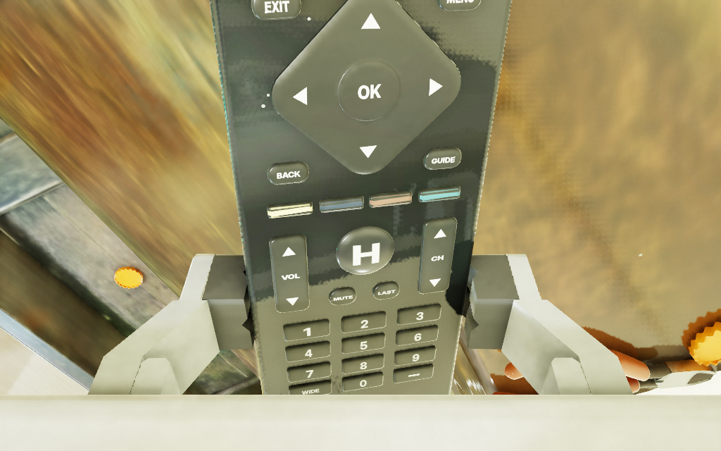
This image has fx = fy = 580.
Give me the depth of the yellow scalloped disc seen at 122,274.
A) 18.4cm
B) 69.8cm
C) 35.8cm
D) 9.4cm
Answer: B)
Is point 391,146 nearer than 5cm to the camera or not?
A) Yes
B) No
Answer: B)
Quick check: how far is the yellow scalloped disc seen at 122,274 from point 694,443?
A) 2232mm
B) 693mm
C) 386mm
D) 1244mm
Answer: B)
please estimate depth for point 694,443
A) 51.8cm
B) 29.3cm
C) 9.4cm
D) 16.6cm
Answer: C)
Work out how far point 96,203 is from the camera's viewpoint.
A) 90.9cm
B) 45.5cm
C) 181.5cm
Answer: B)
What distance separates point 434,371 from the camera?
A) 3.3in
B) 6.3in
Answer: B)
